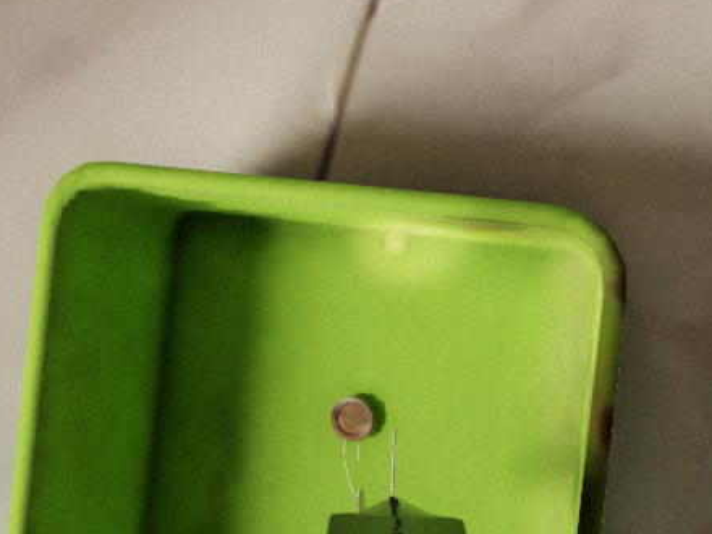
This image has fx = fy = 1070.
Q: Need depth of the point at (465, 78) from the camera.
A: 25.8 centimeters.
Q: From this vantage point, how far off is the small brown button at (360, 416)?
A: 26.1 centimeters.
Q: How far is the point at (497, 437) from me, looking through this camera?
A: 25.4 centimeters.
Q: Tell me the distance between the camera and the point at (610, 104).
A: 24.9 centimeters.
Q: Could you estimate how far the point at (651, 157) is from the camera?
A: 24.7 centimeters.
